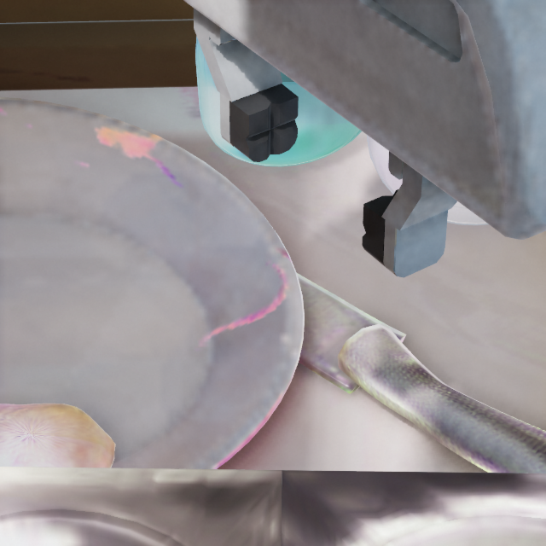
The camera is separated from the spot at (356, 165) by 86.9 cm.
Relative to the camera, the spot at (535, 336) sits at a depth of 79.9 cm.
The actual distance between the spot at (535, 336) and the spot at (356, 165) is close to 11.8 cm.
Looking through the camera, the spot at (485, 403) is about 77.5 cm away.
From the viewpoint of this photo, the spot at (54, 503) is 38.9 cm away.
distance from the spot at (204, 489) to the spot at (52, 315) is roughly 41.9 cm
